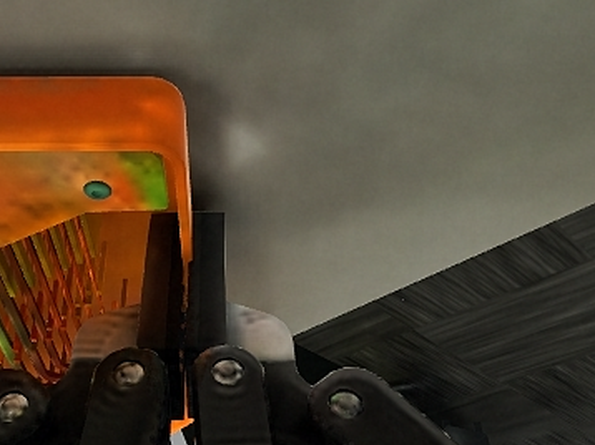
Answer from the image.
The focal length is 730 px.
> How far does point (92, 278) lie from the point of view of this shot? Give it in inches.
5.8 inches.
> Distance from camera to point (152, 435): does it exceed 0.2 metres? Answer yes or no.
No.
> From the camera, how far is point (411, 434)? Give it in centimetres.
11.2 centimetres.
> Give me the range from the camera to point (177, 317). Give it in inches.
5.1 inches.
